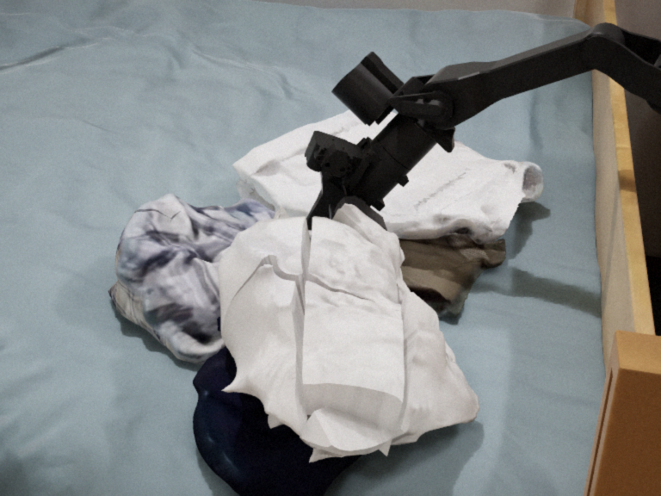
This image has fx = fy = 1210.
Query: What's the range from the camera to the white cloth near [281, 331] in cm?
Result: 111
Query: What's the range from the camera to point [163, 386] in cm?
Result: 127
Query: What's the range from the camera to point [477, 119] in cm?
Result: 187
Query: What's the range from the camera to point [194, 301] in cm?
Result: 127
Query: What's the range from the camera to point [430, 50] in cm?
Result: 217
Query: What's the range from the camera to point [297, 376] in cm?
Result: 109
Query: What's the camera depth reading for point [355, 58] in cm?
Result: 210
